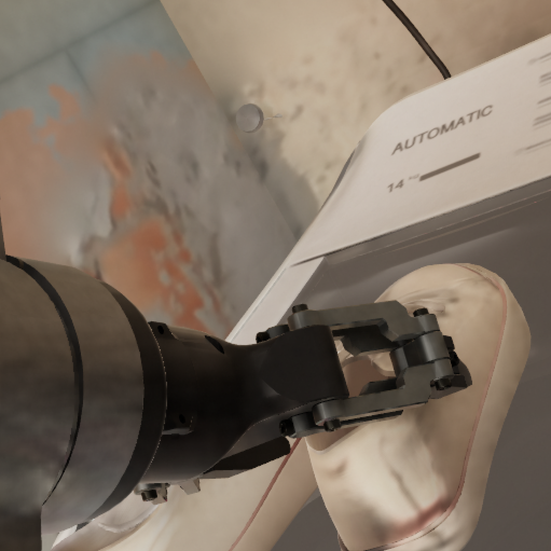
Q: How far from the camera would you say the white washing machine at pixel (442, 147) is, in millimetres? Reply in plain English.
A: 840 millimeters from the camera.
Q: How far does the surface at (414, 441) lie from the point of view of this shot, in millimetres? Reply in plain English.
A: It's roughly 457 millimeters from the lens.
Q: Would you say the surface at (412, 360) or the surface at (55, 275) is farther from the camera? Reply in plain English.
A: I think the surface at (412, 360).
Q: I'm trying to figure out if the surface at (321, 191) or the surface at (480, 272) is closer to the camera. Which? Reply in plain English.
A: Looks like the surface at (480, 272).
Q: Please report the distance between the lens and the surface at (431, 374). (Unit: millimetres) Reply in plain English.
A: Its depth is about 404 millimeters.
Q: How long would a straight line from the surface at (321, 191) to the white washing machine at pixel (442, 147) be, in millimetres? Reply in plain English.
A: My estimate is 367 millimeters.
